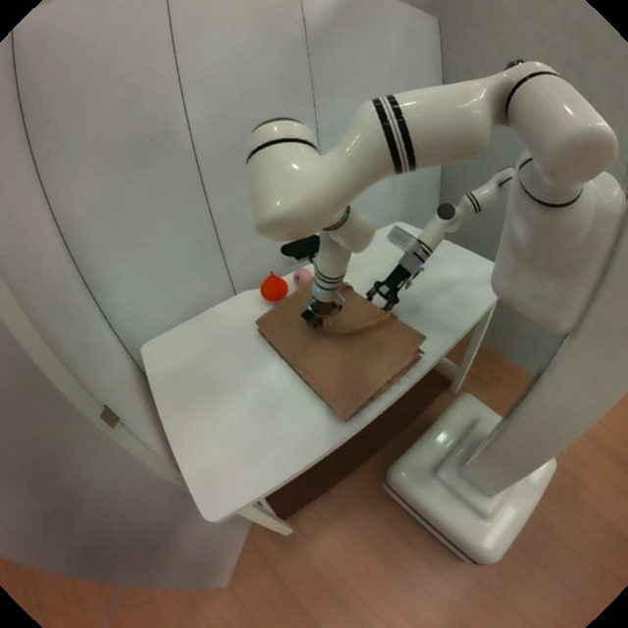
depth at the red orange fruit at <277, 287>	0.840 m
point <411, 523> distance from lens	0.910 m
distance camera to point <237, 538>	0.853 m
